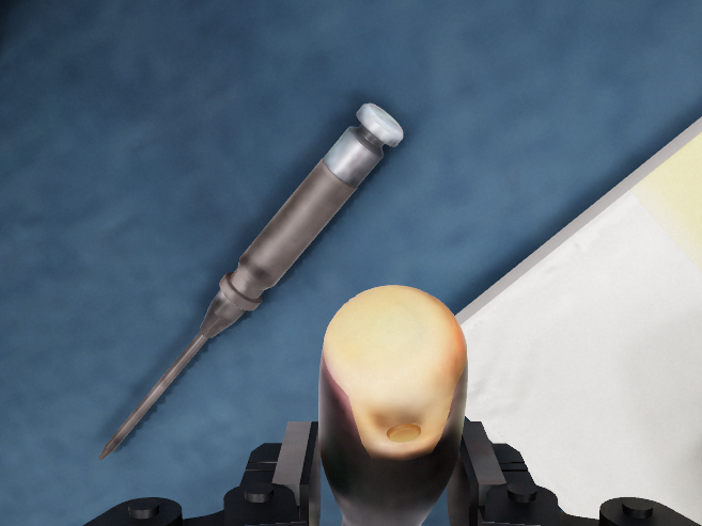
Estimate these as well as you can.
For the spot at pixel (415, 484) and the spot at pixel (156, 30), whose distance to the camera is larger? Reply in plain English. That would be the spot at pixel (156, 30).
What's the camera's distance to the spot at pixel (98, 491)? Reply in plain English. About 38 centimeters from the camera.
How much distance separates the camera from the spot at pixel (5, 335)? Reply in plain English. Its depth is about 35 centimeters.
camera distance: the spot at pixel (55, 114) less than the spot at pixel (448, 360)? Yes or no? no
I'd like the distance from the camera to the spot at pixel (87, 307). Reply in plain English. The spot at pixel (87, 307) sits about 35 centimeters away.
How far is the spot at pixel (448, 360) from the spot at pixel (55, 114)? Reply in plain English. I get 21 centimeters.
